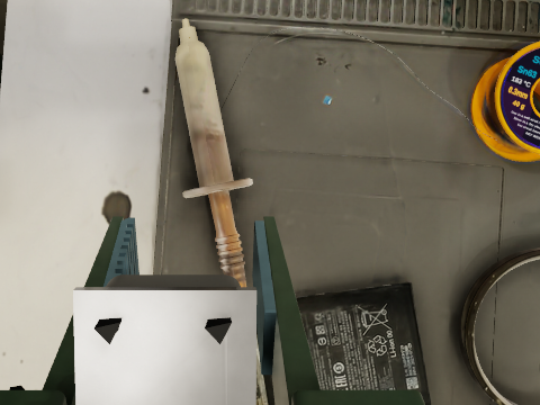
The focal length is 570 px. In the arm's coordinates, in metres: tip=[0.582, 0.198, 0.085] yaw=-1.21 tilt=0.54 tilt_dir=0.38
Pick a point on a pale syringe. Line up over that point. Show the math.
Pale syringe: pixel (192, 93)
Where the gripper would land: (204, 237)
Gap right in the image ≈ -0.005 m
Gap up in the image ≈ 0.071 m
Image right, in the arm's axes = (cos(yaw), sin(yaw)) = (cos(-1.21), sin(-1.21)) = (0.353, -0.936)
Image up, in the arm's axes = (-sin(yaw), cos(yaw)) = (0.936, 0.353)
Move = gap right · image right + gap up · image up = -0.005 · (0.353, -0.936) + 0.071 · (0.936, 0.353) = (0.065, 0.030) m
Target = tip + move = (0.582, 0.198) + (0.065, 0.030) = (0.647, 0.228) m
Length of the move = √(0.065² + 0.030²) = 0.072 m
Lined up already (within 0.02 m)? 0.072 ≥ 0.02, so no
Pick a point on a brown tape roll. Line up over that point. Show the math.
Brown tape roll: pixel (476, 375)
Where the gripper would land: (204, 237)
Gap right in the image ≈ 0.135 m
Gap up in the image ≈ -0.068 m
Image right, in the arm's axes = (cos(yaw), sin(yaw)) = (cos(-1.21), sin(-1.21)) = (0.353, -0.936)
Image up, in the arm's axes = (-sin(yaw), cos(yaw)) = (0.936, 0.353)
Move = gap right · image right + gap up · image up = 0.135 · (0.353, -0.936) + (-0.068) · (0.936, 0.353) = (-0.016, -0.150) m
Target = tip + move = (0.582, 0.198) + (-0.016, -0.150) = (0.566, 0.048) m
Length of the move = √((-0.016)² + (-0.150)²) = 0.151 m
Lined up already (within 0.02 m)? 0.151 ≥ 0.02, so no
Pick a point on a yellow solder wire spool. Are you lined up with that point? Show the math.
Yellow solder wire spool: pixel (515, 113)
Where the gripper would land: (204, 237)
Gap right in the image ≈ 0.147 m
Gap up in the image ≈ 0.059 m
Image right, in the arm's axes = (cos(yaw), sin(yaw)) = (cos(-1.21), sin(-1.21)) = (0.353, -0.936)
Image up, in the arm's axes = (-sin(yaw), cos(yaw)) = (0.936, 0.353)
Move = gap right · image right + gap up · image up = 0.147 · (0.353, -0.936) + 0.059 · (0.936, 0.353) = (0.107, -0.117) m
Target = tip + move = (0.582, 0.198) + (0.107, -0.117) = (0.689, 0.081) m
Length of the move = √(0.107² + (-0.117)²) = 0.159 m
Lined up (within 0.02 m)? 0.159 ≥ 0.02, so no
